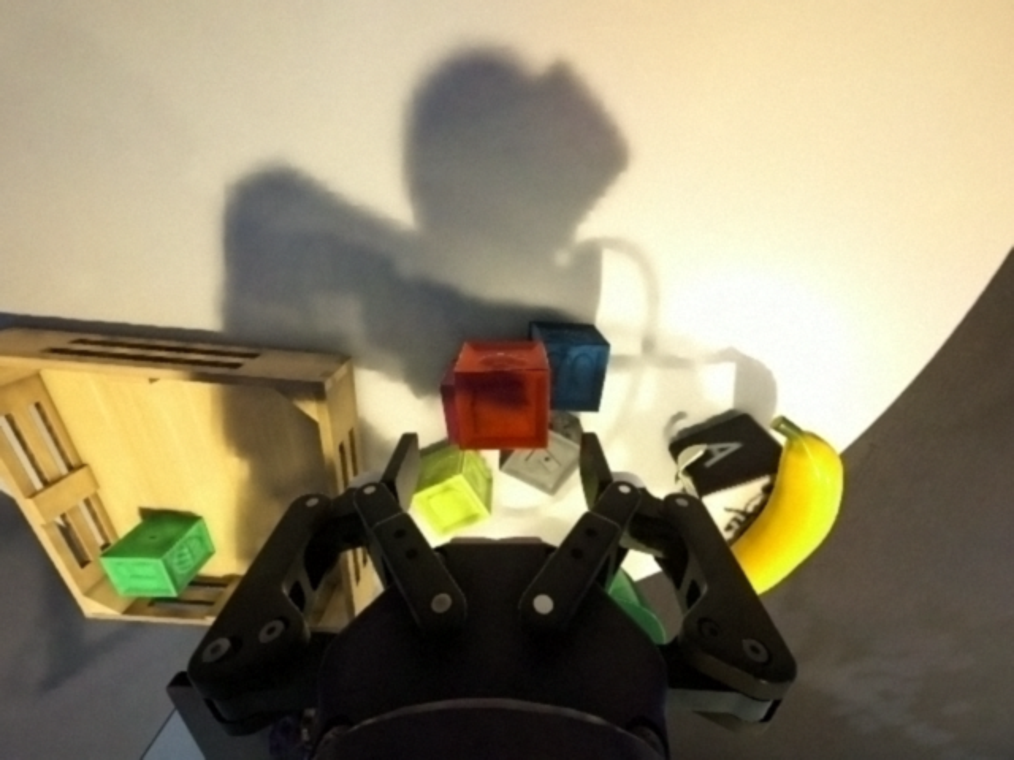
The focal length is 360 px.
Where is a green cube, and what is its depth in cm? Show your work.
Location: (156, 540)
Edge pixels: (136, 526), (185, 585)
Apparent span = sqrt((185 - 136)**2 + (585 - 526)**2) = 77 px
Physical span ~ 7.7 cm
Depth = focal length * physical span / apparent span = 360 * 7.7 / 77 = 36.0 cm
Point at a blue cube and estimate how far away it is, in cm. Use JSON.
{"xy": [588, 361], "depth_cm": 25.7}
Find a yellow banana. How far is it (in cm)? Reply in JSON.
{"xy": [808, 501], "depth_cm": 24.4}
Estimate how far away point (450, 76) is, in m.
0.232
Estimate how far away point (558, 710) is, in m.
0.059
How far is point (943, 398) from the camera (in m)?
1.145
